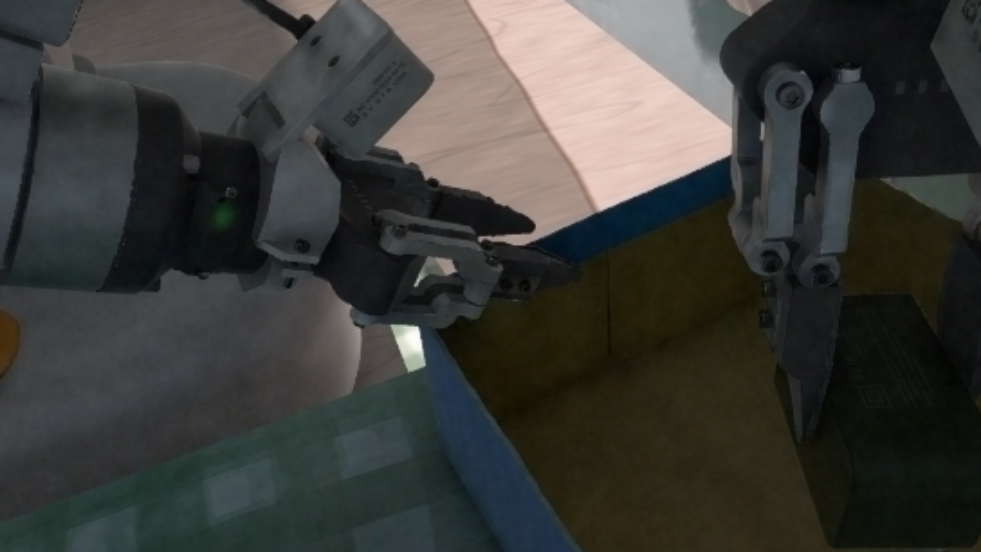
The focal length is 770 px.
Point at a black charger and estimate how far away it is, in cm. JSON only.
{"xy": [920, 471], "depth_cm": 18.9}
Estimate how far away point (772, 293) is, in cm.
20.3
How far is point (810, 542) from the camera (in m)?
0.352
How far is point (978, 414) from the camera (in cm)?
19.8
